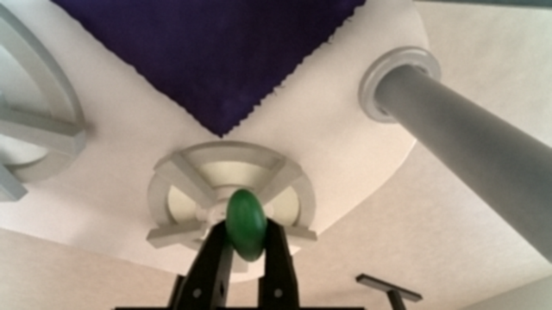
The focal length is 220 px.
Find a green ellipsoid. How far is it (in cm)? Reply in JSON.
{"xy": [249, 244], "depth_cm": 10.6}
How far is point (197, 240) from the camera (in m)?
0.199
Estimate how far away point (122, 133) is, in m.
0.138
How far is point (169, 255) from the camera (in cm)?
21.9
